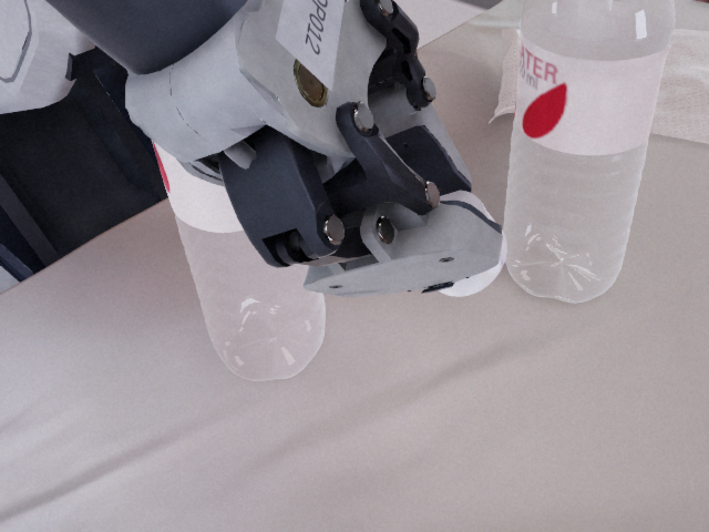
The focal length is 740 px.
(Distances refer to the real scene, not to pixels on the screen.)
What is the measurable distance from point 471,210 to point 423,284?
4.0 centimetres

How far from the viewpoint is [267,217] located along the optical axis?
0.185 metres

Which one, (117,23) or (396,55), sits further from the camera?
(396,55)

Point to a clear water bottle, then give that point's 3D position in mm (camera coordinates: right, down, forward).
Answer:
(565, 181), at (104, -42, 366)

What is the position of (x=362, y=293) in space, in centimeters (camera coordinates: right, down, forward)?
(0.3, 0.9, 24.8)

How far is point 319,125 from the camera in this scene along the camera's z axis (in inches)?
6.99

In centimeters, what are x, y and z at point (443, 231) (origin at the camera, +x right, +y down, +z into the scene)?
(2.5, -1.0, 20.5)

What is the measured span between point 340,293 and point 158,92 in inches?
3.88

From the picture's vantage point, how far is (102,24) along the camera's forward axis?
0.531 ft

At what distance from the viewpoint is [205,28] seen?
0.162m

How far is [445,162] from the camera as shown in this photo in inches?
9.84

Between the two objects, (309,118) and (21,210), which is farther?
(21,210)

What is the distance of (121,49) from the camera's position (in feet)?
0.552

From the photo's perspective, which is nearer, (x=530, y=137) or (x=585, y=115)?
(x=585, y=115)

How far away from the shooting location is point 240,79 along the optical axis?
0.160m

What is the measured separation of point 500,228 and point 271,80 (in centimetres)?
9.0

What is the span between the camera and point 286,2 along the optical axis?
17.7 centimetres

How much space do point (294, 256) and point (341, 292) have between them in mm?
54
